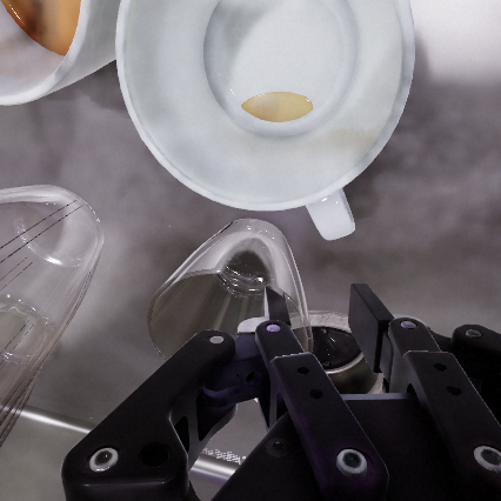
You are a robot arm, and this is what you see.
The spot at pixel (443, 37) lies roughly 130 mm from the fingertips.
From the end effector fingertips to the spot at pixel (389, 142) it is 91 mm.
To face the spot at pixel (40, 492) head-on, the arm should shift in its camera frame down.
